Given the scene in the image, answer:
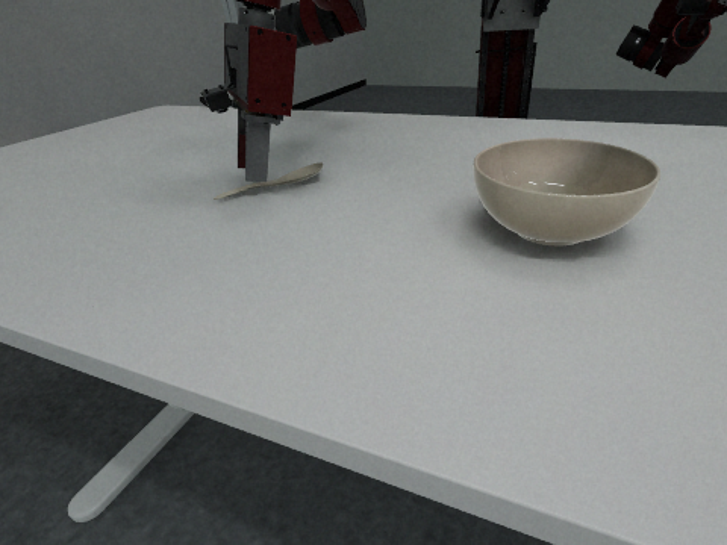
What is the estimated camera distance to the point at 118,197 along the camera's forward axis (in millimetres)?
543

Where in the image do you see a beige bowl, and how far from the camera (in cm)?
[576,197], 28.4 cm

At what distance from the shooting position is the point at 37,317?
33.4 cm

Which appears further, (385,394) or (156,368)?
(156,368)

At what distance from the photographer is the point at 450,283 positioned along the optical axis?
32.0cm

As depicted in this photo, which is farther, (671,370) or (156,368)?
(156,368)

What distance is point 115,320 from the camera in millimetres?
321

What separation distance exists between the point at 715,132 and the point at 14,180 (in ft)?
3.447

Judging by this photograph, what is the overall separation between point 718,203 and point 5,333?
655 millimetres

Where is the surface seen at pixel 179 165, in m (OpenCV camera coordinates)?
(-0.276, -0.161, 0.639)

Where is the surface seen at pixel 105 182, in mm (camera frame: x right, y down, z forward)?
(-358, -126, 598)

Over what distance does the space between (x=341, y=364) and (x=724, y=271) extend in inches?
12.03

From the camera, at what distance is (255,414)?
0.235 metres

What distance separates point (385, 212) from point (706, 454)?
13.00 inches

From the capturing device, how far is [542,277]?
31.5cm

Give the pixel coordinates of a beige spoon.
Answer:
(306,171)

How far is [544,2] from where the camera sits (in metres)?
0.909

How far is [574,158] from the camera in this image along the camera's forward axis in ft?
1.311

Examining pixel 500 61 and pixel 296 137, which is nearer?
pixel 296 137
